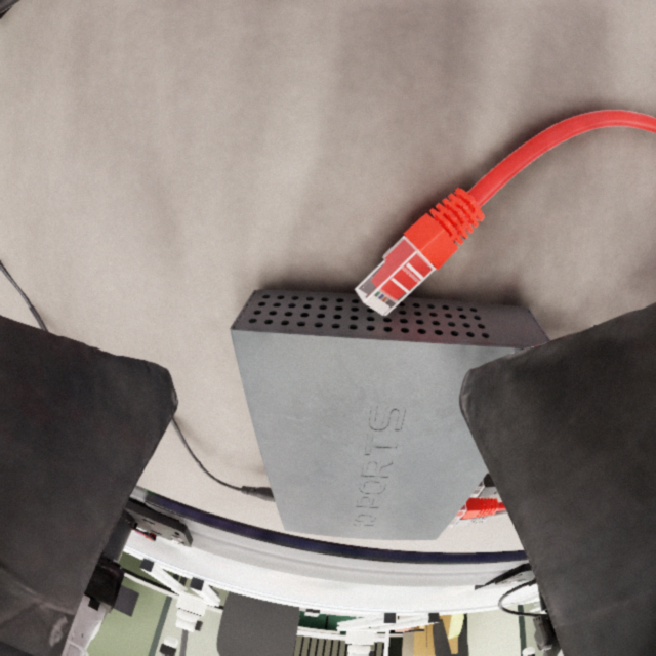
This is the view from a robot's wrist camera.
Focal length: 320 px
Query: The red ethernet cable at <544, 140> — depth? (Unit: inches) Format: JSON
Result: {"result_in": 2.6}
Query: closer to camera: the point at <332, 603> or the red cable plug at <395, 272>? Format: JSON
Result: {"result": "red cable plug at <395, 272>"}
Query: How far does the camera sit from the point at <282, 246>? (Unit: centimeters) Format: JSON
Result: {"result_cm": 10.4}
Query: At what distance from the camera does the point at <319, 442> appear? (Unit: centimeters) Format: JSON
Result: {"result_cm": 11.7}
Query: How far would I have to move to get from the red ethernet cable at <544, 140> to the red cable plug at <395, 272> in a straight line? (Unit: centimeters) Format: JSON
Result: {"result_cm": 6.0}
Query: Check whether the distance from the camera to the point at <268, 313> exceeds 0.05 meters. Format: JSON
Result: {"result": true}
